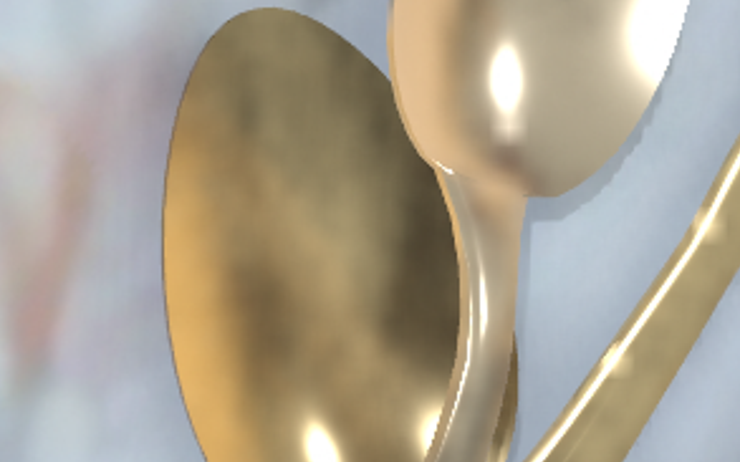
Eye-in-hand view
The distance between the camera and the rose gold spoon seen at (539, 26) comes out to 178 mm.
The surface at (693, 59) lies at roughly 188 mm from the camera.
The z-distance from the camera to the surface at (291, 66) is 166 mm.
